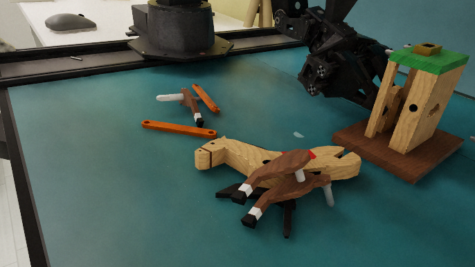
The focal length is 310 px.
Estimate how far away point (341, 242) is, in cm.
27.7
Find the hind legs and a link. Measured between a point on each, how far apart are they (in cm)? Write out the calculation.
Hind legs: pixel (290, 166), depth ≈ 27.7 cm
Link: pixel (201, 131), depth ≈ 40.8 cm
Difference in the image plane ≈ 11.0 cm
Depth difference = 40.8 - 27.7 = 13.1 cm
Straight-line distance = √(difference in the image plane² + depth difference²) = √(11.0² + 13.1²) = 17.1 cm
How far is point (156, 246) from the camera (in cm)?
26.0
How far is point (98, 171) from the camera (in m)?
0.335
